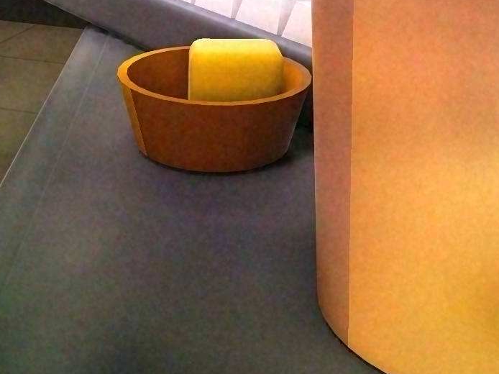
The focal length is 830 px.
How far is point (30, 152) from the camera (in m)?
0.184
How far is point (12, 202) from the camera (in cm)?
16.0
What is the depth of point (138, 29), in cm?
25.2
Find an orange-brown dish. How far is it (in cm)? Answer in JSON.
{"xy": [237, 130], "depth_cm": 16.5}
